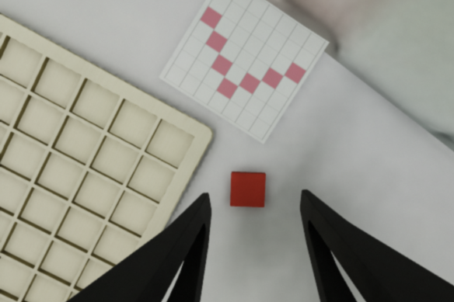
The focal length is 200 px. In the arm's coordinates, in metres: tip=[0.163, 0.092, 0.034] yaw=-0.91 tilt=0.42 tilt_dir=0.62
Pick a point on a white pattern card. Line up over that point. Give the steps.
White pattern card: pixel (266, 63)
Going straight down, the gripper lands at: (252, 178)
Error right in the picture ≈ 0.012 m
Error up in the picture ≈ 0.084 m
Picture right, in the arm's axes = (cos(yaw), sin(yaw)) = (cos(-0.91), sin(-0.91)) = (0.614, -0.790)
Picture up, in the arm's axes = (-sin(yaw), cos(yaw)) = (0.790, 0.614)
Move = error right · picture right + error up · picture up = 0.012 · (0.614, -0.790) + 0.084 · (0.790, 0.614) = (0.074, 0.042) m
Target = tip + move = (0.163, 0.092) + (0.074, 0.042) = (0.237, 0.134) m
Length of the move = √(0.074² + 0.042²) = 0.085 m
Lined up before the move (within 0.02 m)? 0.085 ≥ 0.02, so no
